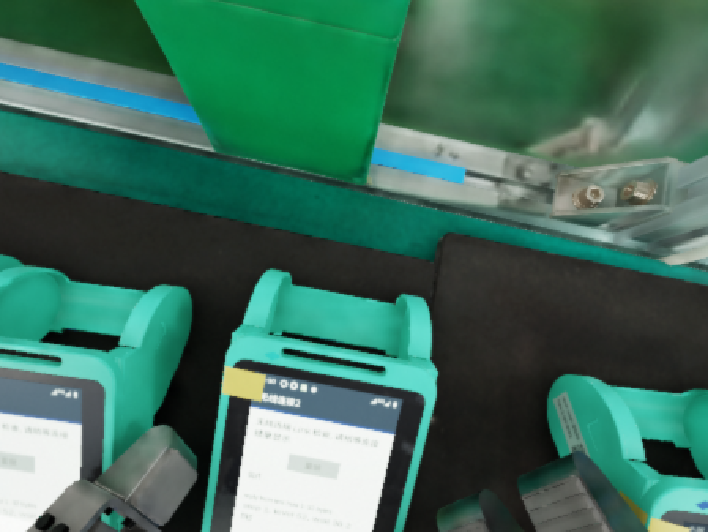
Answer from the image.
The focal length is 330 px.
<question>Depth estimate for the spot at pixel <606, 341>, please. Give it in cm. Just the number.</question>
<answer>17.9</answer>
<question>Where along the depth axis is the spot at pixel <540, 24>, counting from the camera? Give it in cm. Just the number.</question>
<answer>23.7</answer>
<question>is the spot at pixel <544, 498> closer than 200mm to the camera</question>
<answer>Yes.</answer>
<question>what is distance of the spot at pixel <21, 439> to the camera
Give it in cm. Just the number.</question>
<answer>10.2</answer>
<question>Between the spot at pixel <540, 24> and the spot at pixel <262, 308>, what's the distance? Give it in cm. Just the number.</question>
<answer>25.7</answer>
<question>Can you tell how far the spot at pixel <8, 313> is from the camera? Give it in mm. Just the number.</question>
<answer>132</answer>
